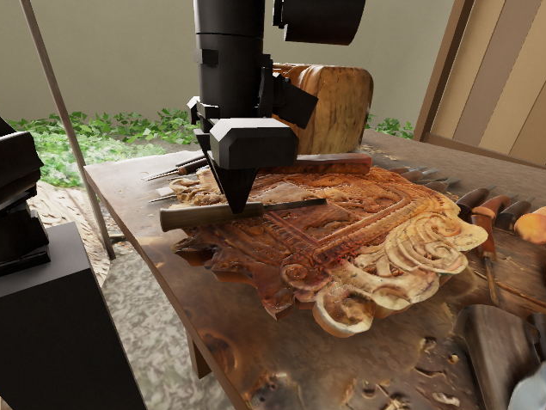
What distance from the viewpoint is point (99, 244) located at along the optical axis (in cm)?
160.7

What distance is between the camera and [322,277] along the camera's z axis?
0.247 metres

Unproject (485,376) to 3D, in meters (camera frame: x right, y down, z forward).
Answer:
(0.165, 0.135, 0.205)

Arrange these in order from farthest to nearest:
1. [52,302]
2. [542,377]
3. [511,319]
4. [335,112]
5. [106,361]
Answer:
[335,112] → [106,361] → [52,302] → [511,319] → [542,377]

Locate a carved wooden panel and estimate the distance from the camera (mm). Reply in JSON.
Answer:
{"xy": [404, 225], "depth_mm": 329}

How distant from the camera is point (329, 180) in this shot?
449 mm

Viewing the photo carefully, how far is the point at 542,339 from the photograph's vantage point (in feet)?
0.800

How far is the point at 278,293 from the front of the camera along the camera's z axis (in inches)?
9.04

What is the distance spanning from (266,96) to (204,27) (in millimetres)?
69

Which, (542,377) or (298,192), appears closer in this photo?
(542,377)

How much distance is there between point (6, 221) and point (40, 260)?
0.200 feet

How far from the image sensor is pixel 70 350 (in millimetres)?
356

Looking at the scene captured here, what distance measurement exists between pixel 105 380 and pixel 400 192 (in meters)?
0.548

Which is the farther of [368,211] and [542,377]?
[368,211]

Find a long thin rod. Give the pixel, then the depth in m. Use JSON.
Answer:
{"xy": [42, 56], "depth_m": 1.245}

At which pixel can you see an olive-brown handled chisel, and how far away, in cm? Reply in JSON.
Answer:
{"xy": [218, 215], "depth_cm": 30.2}

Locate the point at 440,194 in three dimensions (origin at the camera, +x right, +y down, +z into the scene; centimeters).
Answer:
(24.9, -1.1, 41.7)

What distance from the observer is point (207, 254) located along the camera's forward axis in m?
0.278

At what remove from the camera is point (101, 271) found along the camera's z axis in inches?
54.41

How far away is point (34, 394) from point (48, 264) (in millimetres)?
191
